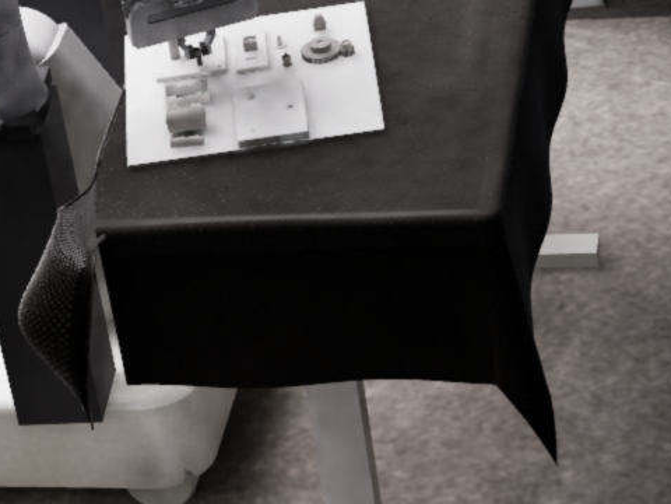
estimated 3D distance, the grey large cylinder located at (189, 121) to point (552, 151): 1.46 m.
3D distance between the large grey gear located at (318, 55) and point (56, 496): 0.98 m.
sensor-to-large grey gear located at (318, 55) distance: 4.46 m.
